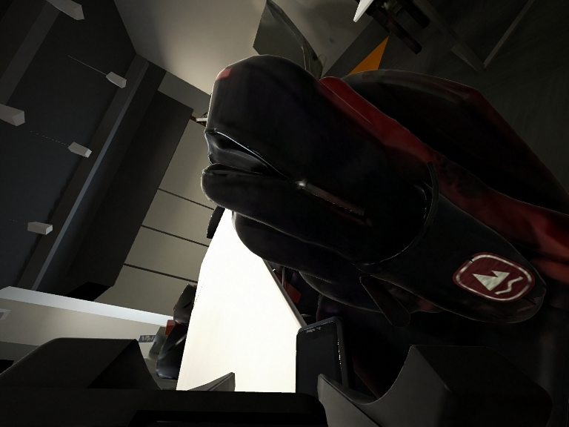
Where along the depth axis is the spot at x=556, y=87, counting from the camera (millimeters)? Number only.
711
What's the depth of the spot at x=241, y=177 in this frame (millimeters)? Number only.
202
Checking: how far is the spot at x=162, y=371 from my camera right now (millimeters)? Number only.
1299
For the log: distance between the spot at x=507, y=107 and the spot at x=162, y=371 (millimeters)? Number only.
2221
